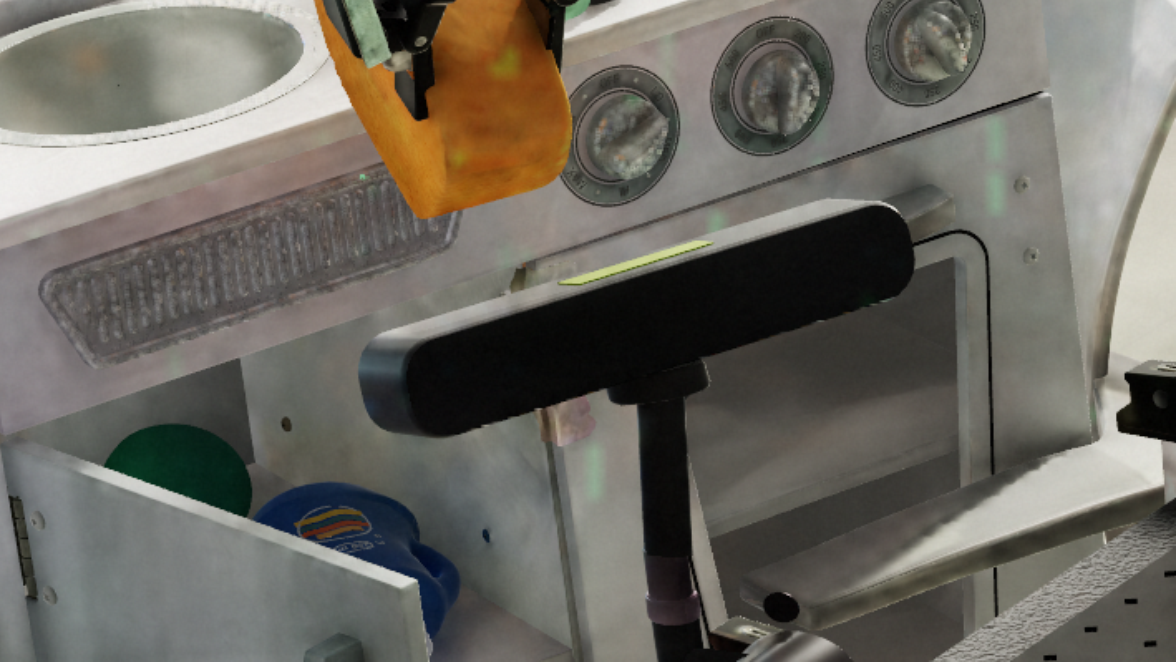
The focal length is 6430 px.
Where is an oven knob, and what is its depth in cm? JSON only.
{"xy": [627, 140], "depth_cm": 259.0}
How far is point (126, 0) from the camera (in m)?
2.707
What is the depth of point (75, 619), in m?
2.506
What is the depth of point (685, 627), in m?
1.925
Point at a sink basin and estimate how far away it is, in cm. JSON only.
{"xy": [223, 75], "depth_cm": 267.5}
